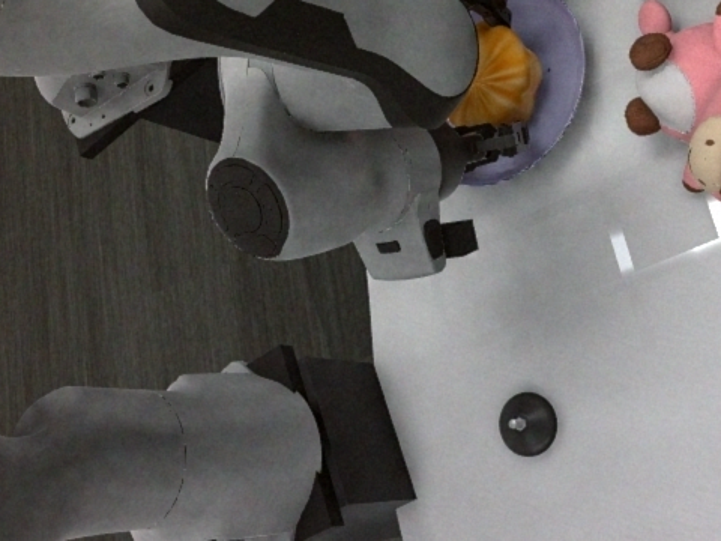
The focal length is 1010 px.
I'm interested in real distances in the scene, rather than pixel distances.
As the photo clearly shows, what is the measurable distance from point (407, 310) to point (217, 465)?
0.266 metres

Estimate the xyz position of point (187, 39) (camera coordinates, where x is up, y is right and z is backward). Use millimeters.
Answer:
(116, -87, -514)

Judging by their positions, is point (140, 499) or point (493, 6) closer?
point (140, 499)

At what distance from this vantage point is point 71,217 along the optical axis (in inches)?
99.59

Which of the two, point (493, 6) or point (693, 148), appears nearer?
point (693, 148)

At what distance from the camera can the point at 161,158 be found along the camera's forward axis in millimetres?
2344

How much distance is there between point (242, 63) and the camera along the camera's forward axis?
2.185 feet

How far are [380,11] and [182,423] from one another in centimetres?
37.1

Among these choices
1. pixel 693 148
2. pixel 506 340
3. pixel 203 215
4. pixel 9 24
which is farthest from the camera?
pixel 203 215

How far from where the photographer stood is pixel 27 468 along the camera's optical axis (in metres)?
0.653

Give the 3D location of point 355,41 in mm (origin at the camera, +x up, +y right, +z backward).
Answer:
(129, -3, -571)

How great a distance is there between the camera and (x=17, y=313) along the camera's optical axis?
2.617m

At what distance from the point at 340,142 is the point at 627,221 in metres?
0.293

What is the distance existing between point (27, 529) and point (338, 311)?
1329 millimetres

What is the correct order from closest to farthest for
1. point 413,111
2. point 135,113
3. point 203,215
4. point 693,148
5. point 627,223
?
point 413,111
point 693,148
point 627,223
point 135,113
point 203,215

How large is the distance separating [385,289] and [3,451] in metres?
0.444

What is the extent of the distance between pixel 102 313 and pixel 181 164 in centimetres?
40.7

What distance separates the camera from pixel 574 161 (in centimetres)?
89.1

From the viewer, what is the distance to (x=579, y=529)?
841 mm

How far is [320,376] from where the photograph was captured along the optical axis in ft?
3.036

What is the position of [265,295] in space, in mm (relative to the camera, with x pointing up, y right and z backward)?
(-51, -195, -2078)

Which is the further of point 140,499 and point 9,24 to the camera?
point 140,499

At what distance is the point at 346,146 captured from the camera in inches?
27.18
